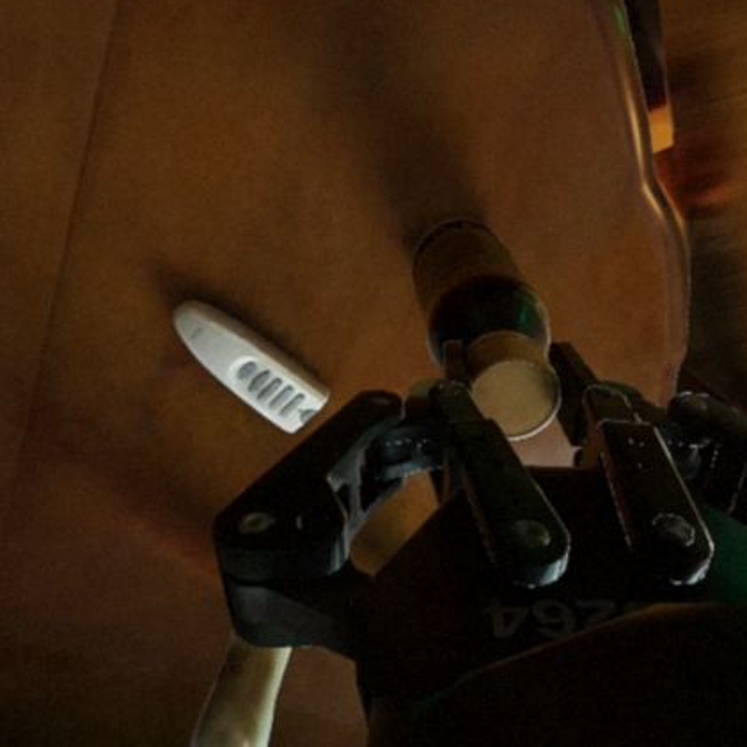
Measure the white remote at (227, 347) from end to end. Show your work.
Actual size ≈ 13.0 cm
Edge pixels: (176, 308), (313, 414)
Size in pixels = √((313 − 176)² + (414 − 308)²) = 173 px
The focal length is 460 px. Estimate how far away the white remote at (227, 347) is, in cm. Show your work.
Depth = focal length × actual size / size in pixels = 460 × 13.0 / 173 = 34.6 cm
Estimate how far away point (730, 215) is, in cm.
108.5
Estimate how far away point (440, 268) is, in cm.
23.0
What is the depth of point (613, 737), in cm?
3.5
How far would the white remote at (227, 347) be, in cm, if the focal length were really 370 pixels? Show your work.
Depth = focal length × actual size / size in pixels = 370 × 13.0 / 173 = 27.8 cm
